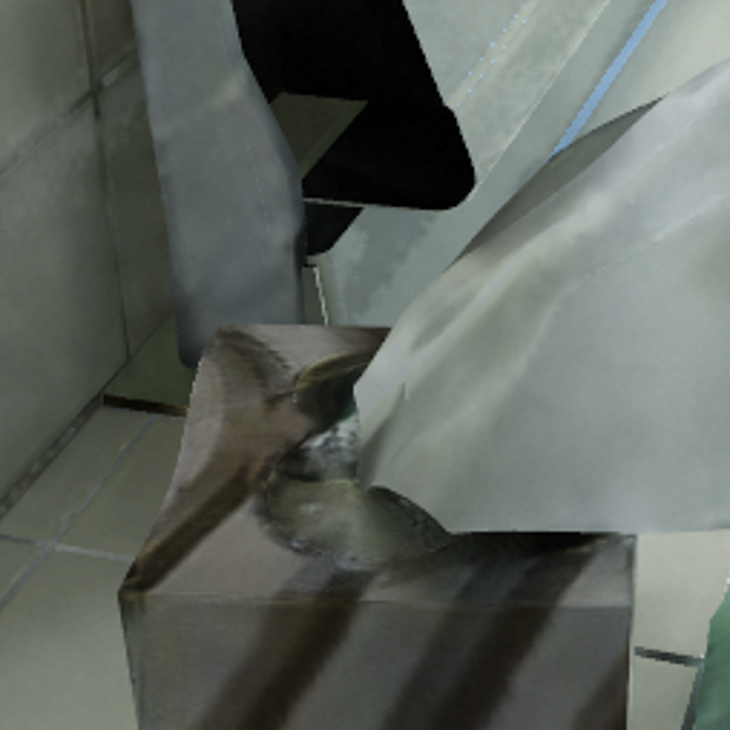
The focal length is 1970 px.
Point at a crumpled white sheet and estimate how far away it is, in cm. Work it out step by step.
Position in the image: (642, 314)
Endpoints: (617, 118), (617, 531)
Size in pixels = 531 - 118 = 413 px
Real size ≈ 9.9 cm
Distance from the camera = focal length * real size / size in pixels = 1970 * 9.9 / 413 = 47.2 cm
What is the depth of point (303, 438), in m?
0.474
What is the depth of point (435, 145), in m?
0.703
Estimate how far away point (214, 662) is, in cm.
43.2
